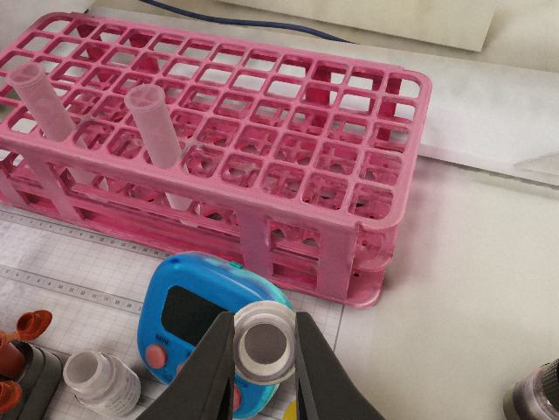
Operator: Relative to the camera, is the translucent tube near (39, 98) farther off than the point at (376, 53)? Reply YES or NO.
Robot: NO
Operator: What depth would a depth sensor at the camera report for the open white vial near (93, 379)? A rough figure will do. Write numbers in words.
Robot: seven inches
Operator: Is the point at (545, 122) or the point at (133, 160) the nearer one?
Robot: the point at (133, 160)
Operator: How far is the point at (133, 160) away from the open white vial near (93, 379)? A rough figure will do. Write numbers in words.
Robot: four inches
